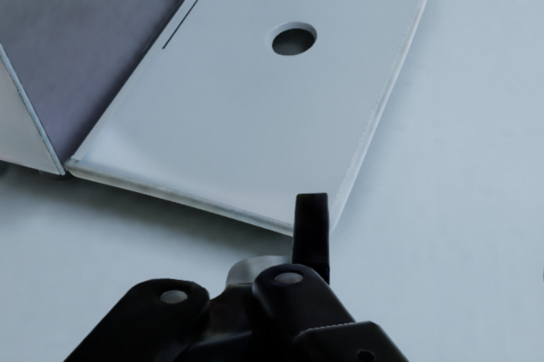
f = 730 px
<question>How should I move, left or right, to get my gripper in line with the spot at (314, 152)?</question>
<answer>Left, I think.</answer>
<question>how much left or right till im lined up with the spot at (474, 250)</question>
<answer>Roughly 1.1 inches right.</answer>
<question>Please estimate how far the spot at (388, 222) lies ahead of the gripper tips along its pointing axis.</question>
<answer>About 3.4 inches, forward only.</answer>
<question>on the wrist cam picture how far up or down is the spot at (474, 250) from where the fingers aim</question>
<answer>You need 1.7 inches down.</answer>
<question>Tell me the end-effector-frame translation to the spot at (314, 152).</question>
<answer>Shift 1.1 inches left, 0.5 inches down and 3.5 inches forward.</answer>
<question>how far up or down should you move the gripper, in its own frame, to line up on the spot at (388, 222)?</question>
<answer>Move the gripper 1.5 inches down.</answer>
